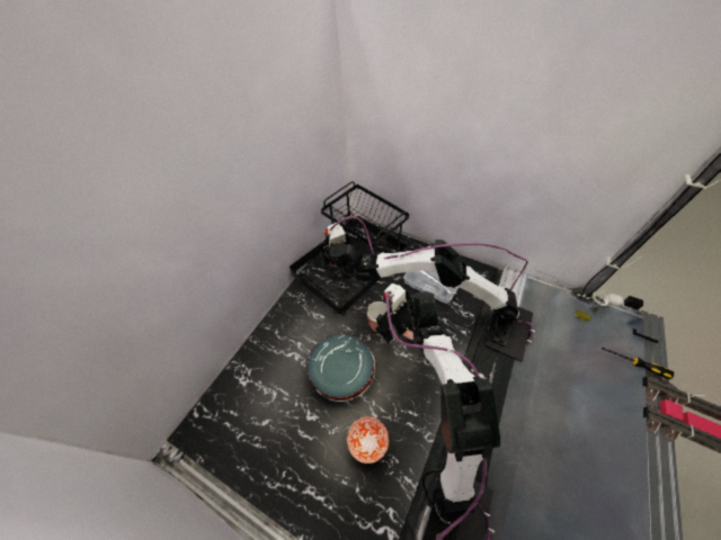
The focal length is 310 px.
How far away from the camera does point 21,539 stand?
374 mm

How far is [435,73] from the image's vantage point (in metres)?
0.85

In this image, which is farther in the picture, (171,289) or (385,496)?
(385,496)

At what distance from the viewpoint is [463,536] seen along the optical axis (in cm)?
76.2

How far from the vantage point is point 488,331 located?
1.09 metres

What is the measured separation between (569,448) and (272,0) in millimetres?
1389

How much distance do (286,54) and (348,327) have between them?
848 millimetres

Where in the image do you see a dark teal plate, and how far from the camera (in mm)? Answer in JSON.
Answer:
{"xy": [331, 360], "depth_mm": 1007}

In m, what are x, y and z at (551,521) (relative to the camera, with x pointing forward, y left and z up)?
(0.781, -0.484, -0.639)

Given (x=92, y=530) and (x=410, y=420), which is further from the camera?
(x=410, y=420)

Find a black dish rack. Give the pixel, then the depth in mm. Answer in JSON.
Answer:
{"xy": [394, 241], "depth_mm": 1314}

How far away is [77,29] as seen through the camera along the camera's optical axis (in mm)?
428

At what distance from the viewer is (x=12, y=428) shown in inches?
21.17

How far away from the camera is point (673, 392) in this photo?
3.160ft

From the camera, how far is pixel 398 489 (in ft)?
2.71

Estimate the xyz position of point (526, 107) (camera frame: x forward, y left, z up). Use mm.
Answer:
(804, -434, 425)

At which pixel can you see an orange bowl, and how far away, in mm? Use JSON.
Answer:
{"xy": [362, 448], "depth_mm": 872}

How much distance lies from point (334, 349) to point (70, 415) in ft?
2.12

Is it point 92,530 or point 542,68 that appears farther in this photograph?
point 542,68

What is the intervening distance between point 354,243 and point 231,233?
0.63 m
